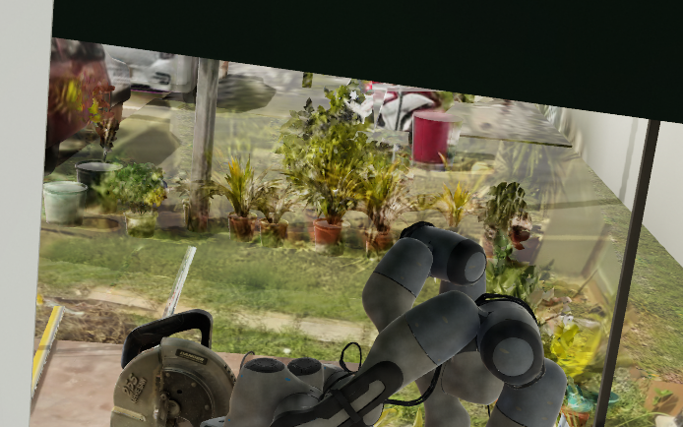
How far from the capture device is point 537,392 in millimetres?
1725

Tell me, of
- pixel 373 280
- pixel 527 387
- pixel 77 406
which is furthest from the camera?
pixel 77 406

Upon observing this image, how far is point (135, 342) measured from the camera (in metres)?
2.28

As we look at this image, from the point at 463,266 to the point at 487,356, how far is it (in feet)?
1.71

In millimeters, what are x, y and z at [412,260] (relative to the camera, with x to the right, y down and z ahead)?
(151, 99, 2157)

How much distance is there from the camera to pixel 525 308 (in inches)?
71.34

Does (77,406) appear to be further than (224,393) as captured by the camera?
Yes

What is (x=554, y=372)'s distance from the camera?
1736 mm

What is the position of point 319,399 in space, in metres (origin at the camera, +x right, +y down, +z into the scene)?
(-0.039, 0.327, 1.781)

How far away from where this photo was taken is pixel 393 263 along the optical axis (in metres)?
2.16

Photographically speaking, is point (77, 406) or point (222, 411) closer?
point (222, 411)

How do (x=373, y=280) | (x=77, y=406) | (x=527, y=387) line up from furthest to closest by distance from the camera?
(x=77, y=406) → (x=373, y=280) → (x=527, y=387)

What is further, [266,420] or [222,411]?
[222,411]

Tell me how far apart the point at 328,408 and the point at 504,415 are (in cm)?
31.2

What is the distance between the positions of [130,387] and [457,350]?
32.36 inches

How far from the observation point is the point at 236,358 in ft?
10.66

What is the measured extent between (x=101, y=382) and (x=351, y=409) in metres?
1.50

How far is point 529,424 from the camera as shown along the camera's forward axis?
173.1 centimetres

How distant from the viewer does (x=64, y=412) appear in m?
2.80

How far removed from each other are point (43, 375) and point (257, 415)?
1443mm

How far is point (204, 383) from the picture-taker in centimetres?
219.1

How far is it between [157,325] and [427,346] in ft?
2.54

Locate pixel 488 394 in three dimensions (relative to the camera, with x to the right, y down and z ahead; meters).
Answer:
(0.339, 0.416, 2.324)
